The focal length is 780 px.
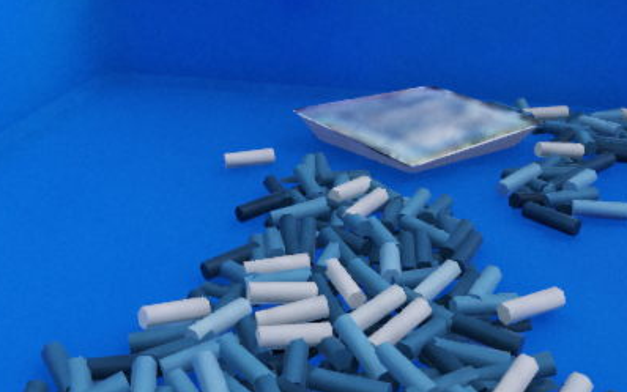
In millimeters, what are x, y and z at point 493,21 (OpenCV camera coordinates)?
(36, -35, 154)

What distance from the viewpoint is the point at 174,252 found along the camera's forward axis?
113 millimetres

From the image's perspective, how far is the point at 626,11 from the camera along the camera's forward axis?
0.481 feet

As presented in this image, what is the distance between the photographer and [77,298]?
10.4 cm

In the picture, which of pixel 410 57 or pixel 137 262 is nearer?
pixel 137 262

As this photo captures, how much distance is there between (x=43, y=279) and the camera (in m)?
0.108

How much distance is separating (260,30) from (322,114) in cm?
3.6

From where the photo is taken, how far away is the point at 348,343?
0.089m

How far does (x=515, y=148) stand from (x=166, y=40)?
0.082 meters

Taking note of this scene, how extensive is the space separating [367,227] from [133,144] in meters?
0.058

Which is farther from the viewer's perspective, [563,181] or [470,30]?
[470,30]

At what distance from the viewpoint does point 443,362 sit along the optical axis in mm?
87

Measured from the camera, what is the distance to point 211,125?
0.515 ft

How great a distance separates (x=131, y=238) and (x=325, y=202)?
29 millimetres

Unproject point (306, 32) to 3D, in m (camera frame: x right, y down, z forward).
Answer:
(-0.002, -0.035, 0.166)

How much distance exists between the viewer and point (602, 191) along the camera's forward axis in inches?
5.03
